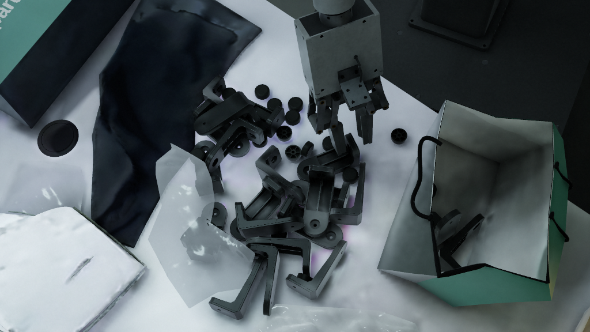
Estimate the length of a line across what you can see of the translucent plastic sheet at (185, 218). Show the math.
True size ≈ 19.4 cm
Edges: (156, 165), (225, 291)
Size in pixels = √((225 - 156)² + (291 - 165)²) = 144 px
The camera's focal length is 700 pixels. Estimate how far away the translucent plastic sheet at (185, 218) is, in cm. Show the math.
Depth = focal length × true size / size in pixels = 700 × 19.4 / 144 = 94.3 cm
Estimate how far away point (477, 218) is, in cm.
89.3
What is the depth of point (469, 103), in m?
1.39
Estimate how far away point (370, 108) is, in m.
0.89
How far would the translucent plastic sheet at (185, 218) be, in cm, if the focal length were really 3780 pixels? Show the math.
Depth = focal length × true size / size in pixels = 3780 × 19.4 / 144 = 509.2 cm
